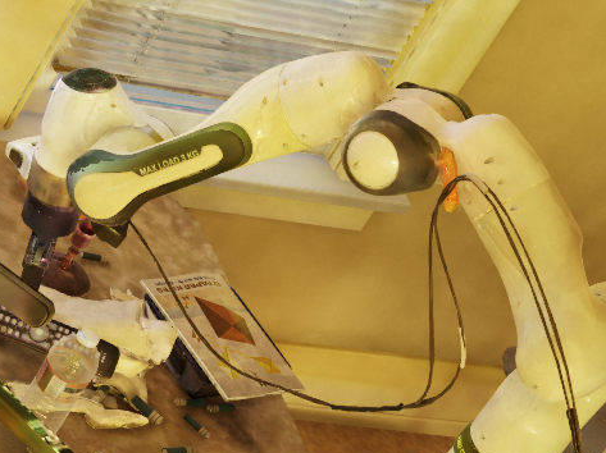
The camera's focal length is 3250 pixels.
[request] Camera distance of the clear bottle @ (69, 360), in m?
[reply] roughly 4.12 metres
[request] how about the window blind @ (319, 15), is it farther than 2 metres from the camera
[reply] yes
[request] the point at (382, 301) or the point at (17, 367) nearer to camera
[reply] the point at (17, 367)
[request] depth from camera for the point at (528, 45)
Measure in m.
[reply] roughly 5.10 metres
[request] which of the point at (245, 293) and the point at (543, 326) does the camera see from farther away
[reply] the point at (245, 293)
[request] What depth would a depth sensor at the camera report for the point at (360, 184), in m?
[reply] roughly 3.89 metres
